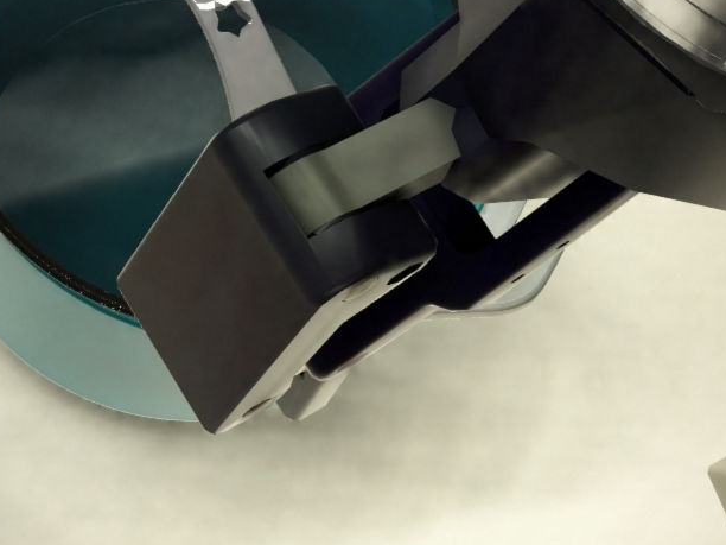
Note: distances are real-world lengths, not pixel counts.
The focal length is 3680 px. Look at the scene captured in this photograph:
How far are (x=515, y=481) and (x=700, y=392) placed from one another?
46mm

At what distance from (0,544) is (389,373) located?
0.298 feet

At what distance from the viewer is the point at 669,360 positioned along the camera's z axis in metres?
0.79

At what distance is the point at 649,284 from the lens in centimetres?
79.8

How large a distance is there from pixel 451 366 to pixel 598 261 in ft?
0.14

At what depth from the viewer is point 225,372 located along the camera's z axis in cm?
50.5

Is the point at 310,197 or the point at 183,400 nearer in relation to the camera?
the point at 310,197

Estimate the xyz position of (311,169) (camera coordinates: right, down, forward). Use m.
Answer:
(-0.007, -0.013, 0.477)

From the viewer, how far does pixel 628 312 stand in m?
0.80

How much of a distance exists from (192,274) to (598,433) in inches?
11.68

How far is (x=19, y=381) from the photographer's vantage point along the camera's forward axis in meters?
0.77

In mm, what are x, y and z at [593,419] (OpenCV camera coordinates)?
(49, 31, 786)

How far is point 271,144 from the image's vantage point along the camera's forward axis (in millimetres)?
476

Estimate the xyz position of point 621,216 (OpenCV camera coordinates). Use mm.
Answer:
(56, -12, 801)

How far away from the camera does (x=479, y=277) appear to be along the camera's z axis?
51.4cm

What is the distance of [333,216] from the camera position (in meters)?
0.48

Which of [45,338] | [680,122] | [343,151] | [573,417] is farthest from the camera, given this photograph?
[573,417]

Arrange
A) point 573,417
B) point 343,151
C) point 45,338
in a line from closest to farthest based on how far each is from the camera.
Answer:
point 343,151 → point 45,338 → point 573,417

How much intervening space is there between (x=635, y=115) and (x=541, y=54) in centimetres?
1.5

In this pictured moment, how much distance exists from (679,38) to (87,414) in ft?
1.20

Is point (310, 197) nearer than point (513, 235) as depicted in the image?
Yes

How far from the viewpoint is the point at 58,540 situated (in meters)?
0.76

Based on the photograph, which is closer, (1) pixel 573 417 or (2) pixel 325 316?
(2) pixel 325 316
